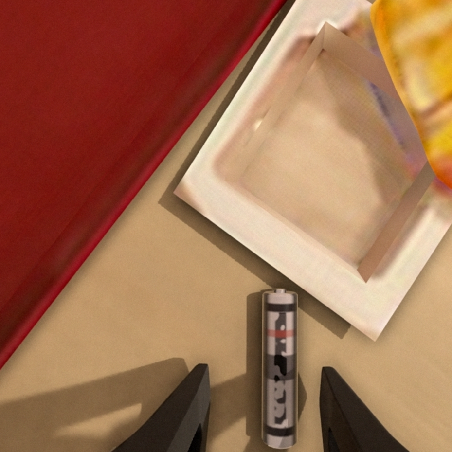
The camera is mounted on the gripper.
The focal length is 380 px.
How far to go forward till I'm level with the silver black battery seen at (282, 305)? 0.9 centimetres
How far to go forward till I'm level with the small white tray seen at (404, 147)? 3.8 centimetres
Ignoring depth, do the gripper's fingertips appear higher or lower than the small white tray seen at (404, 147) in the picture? lower
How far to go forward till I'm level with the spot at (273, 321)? 0.7 centimetres
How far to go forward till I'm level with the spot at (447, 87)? 2.3 centimetres
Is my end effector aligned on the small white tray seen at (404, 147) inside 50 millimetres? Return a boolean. false
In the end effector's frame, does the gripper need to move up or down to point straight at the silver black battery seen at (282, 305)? up
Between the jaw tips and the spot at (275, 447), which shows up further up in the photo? the jaw tips
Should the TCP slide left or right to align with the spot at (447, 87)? right
